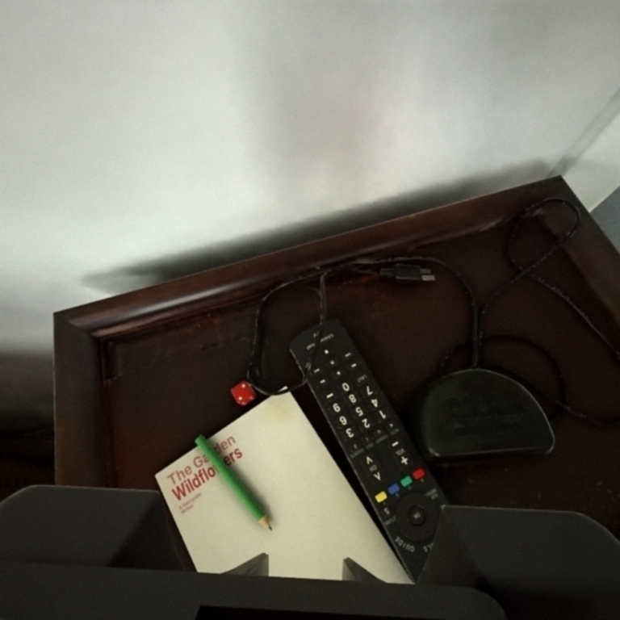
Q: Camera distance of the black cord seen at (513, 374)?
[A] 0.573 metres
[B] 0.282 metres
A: [B] 0.282 metres
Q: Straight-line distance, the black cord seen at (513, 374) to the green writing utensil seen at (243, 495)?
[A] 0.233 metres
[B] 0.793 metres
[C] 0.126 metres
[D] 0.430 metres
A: [A] 0.233 metres
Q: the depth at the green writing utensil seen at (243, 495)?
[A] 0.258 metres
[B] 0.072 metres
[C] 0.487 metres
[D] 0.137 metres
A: [A] 0.258 metres
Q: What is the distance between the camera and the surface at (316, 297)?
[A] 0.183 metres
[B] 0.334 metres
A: [B] 0.334 metres
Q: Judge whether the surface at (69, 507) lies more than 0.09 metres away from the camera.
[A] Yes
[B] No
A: [B] No
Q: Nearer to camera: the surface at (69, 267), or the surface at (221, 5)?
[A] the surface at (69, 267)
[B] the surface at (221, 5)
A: [B] the surface at (221, 5)
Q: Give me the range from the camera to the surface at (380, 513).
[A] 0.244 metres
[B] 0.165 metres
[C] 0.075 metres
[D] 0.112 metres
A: [A] 0.244 metres
